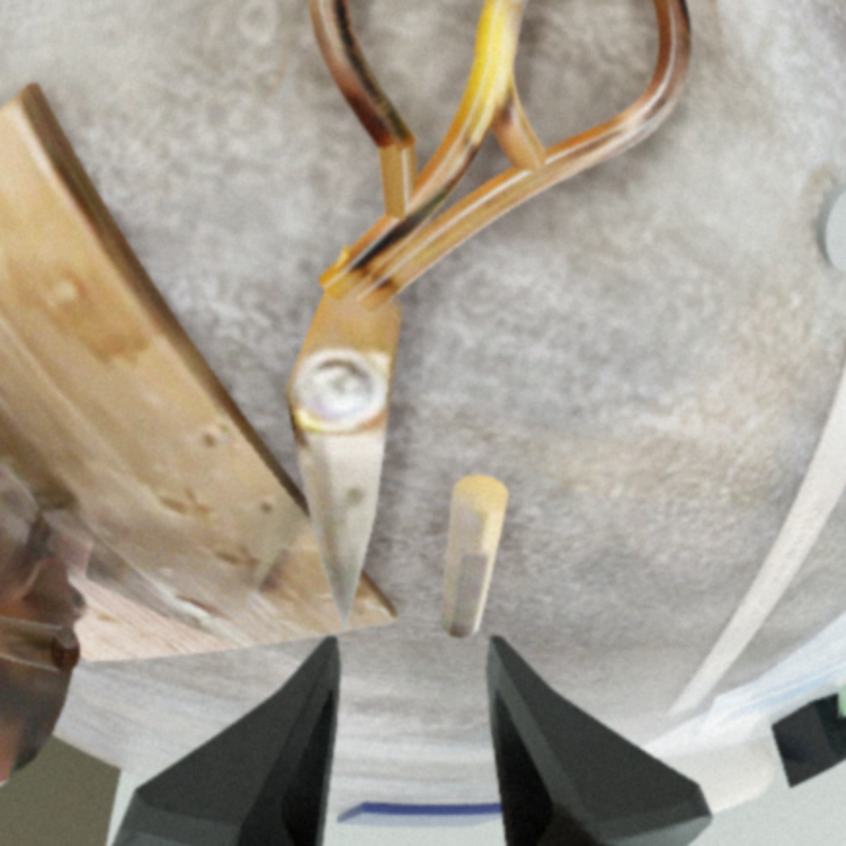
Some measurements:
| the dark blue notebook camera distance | 19 in |
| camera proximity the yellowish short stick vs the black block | The yellowish short stick |
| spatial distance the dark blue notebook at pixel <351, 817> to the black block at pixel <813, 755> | 23 in |
